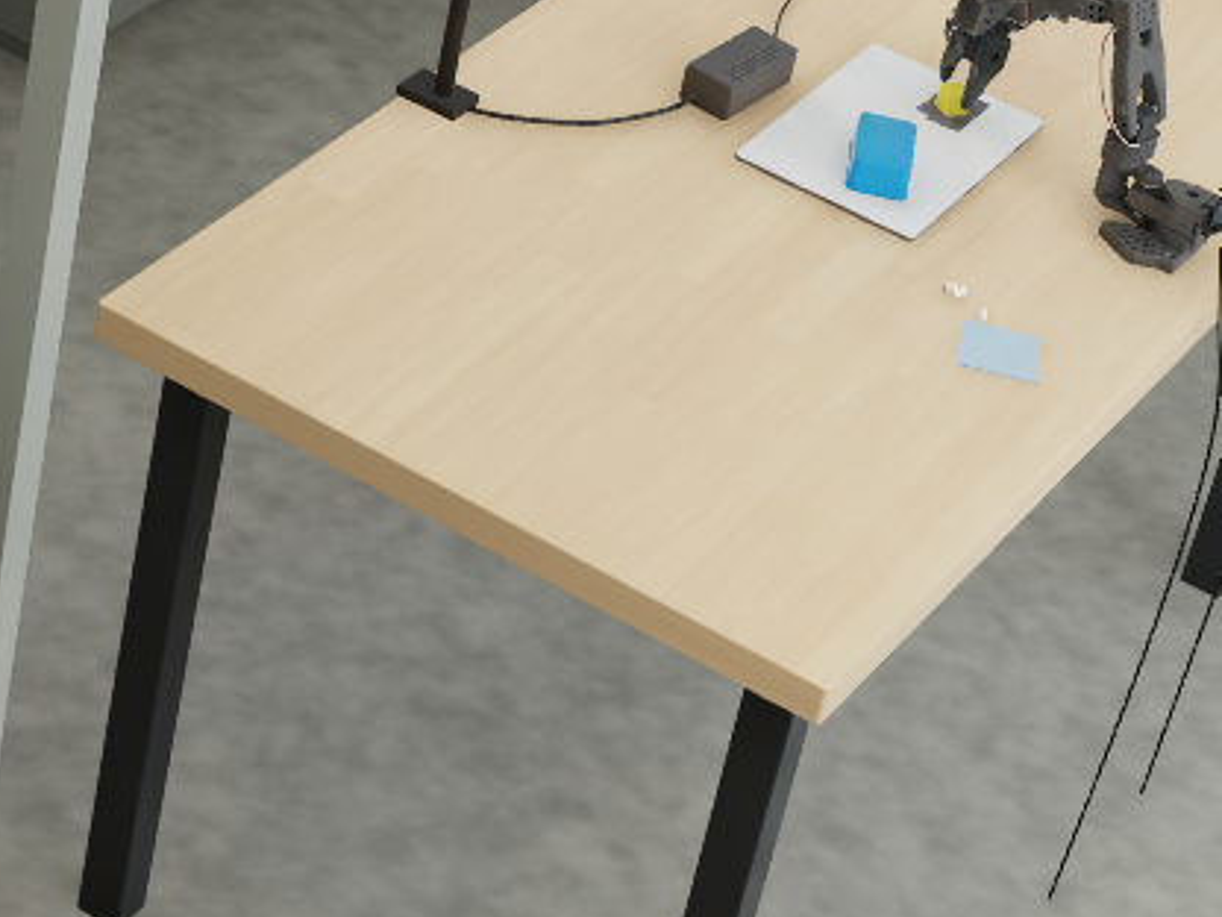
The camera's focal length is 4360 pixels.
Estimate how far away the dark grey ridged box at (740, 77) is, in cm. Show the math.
True size ~ 6.9 cm
Edge pixels: (720, 44), (755, 102)
Size in pixels = sqrt((755 - 720)**2 + (102 - 44)**2) = 68 px
Depth = focal length * true size / size in pixels = 4360 * 6.9 / 68 = 442.4 cm
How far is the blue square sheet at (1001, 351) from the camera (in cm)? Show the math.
True size ~ 7.5 cm
Edge pixels: (960, 341), (1039, 360)
Size in pixels = sqrt((1039 - 960)**2 + (360 - 341)**2) = 81 px
Depth = focal length * true size / size in pixels = 4360 * 7.5 / 81 = 403.7 cm
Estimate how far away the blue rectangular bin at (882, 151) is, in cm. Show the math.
True size ~ 6.6 cm
Edge pixels: (848, 150), (913, 162)
Size in pixels = sqrt((913 - 848)**2 + (162 - 150)**2) = 66 px
Depth = focal length * true size / size in pixels = 4360 * 6.6 / 66 = 436.0 cm
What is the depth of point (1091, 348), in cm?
410.4
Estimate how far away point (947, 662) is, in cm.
489.3
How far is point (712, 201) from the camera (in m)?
4.205
